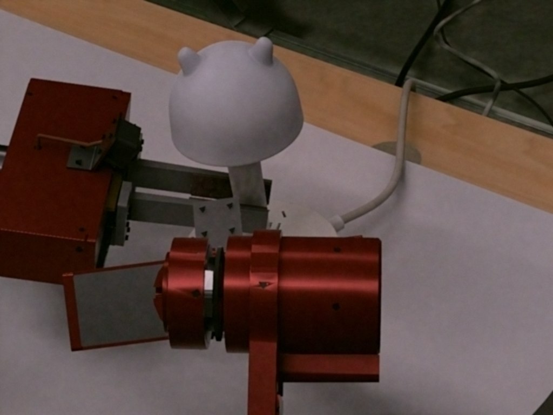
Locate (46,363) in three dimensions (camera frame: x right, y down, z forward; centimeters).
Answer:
(-16.2, 11.0, 118.3)

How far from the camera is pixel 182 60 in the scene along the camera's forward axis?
1.071m

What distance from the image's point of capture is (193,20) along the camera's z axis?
1.548 m

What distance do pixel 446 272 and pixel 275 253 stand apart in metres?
0.483

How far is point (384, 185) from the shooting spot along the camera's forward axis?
1.293 m

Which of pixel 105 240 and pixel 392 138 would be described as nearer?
pixel 105 240

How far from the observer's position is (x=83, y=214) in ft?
3.603

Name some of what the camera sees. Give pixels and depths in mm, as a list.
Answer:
- white lamp power cord (345, 218): 1216 mm
- white table lamp (241, 92): 1061 mm

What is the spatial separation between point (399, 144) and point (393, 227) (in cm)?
9.4

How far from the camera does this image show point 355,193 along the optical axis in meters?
1.290

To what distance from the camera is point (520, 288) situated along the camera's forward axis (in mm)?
1186

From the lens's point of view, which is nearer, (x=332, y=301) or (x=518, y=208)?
(x=332, y=301)

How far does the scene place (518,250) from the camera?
121.7cm

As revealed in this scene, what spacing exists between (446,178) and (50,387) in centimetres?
34.7

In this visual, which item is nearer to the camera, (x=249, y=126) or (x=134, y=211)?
(x=249, y=126)

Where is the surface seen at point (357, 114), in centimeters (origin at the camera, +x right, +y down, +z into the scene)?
(6.8, -7.8, 140.6)

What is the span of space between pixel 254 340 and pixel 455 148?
25.27 inches

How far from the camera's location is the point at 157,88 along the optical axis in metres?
1.430
